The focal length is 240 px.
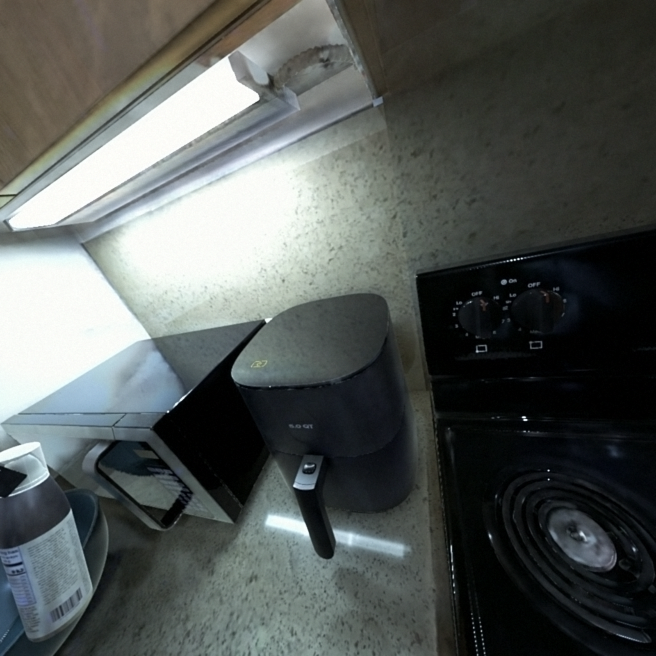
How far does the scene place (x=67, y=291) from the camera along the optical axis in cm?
64.3

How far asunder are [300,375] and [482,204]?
38.9 centimetres

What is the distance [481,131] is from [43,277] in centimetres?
97.8

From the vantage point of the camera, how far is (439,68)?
0.32 m

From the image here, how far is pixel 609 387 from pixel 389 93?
53.3 centimetres

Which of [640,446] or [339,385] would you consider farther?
[640,446]

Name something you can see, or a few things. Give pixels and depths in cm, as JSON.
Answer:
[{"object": "fryer basket", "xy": [336, 485], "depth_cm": 38.0}, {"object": "black air fryer", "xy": [327, 377], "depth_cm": 29.2}, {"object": "bottle", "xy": [42, 525], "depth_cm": 25.6}]

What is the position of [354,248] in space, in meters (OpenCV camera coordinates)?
(0.052, -0.157, 0.476)

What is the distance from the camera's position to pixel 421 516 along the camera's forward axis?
1.268 ft

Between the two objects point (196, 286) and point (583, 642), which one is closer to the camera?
point (583, 642)

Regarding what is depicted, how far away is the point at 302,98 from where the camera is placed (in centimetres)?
38.7

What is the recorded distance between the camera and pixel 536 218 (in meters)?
0.37

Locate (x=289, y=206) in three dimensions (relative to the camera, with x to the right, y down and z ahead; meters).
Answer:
(-0.076, -0.237, 0.471)

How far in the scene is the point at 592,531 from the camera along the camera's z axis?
0.28 metres

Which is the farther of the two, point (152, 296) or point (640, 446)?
point (152, 296)

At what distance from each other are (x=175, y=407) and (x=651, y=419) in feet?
2.30

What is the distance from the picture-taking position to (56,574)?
263 mm

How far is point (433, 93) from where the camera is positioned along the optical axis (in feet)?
1.10
